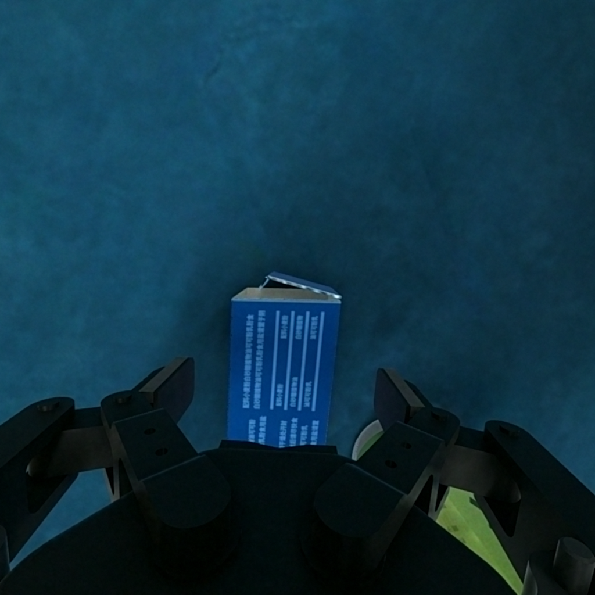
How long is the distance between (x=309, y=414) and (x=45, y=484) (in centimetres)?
10.0

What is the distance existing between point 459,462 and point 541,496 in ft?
0.082

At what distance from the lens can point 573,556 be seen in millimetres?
53

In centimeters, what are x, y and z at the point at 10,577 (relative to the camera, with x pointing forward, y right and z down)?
(4.6, -4.4, 4.2)

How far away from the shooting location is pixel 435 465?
7.3cm

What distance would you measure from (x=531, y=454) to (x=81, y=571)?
10.2 cm

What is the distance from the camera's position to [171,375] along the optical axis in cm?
11.7

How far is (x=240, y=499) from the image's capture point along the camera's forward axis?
0.062 meters

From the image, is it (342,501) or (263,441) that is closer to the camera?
(342,501)

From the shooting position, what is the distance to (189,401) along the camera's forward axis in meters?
0.137

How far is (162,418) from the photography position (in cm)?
7.8

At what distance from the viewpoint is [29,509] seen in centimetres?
7.7

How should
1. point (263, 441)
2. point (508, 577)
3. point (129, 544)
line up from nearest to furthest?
point (129, 544)
point (508, 577)
point (263, 441)

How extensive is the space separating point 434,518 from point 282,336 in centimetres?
8.6

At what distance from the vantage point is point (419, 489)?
64 mm

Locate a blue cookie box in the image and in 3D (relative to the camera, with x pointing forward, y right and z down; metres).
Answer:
(285, 402), at (0.148, -0.006, 0.051)

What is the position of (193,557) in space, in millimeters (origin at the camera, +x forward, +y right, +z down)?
(47, -16, 40)

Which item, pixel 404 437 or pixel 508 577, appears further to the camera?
pixel 508 577
